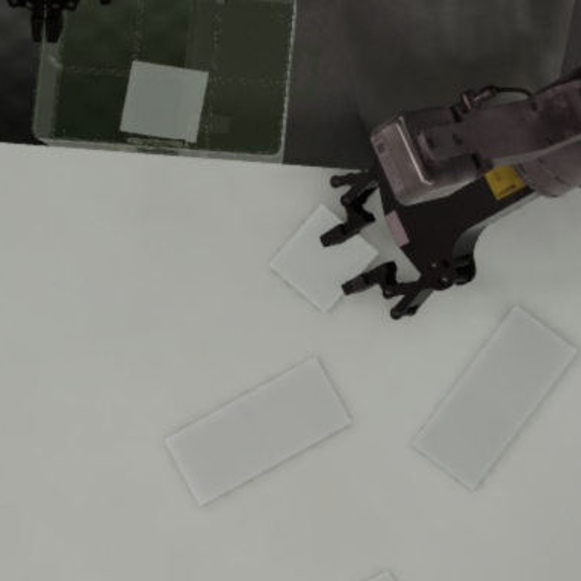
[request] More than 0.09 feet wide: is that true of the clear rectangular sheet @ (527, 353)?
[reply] Yep.
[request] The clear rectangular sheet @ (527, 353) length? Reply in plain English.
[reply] The longest measurement of the clear rectangular sheet @ (527, 353) is around 0.4 feet.
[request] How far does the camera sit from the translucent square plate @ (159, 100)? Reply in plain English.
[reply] In camera coordinates, the translucent square plate @ (159, 100) has a depth of 4.4 feet.
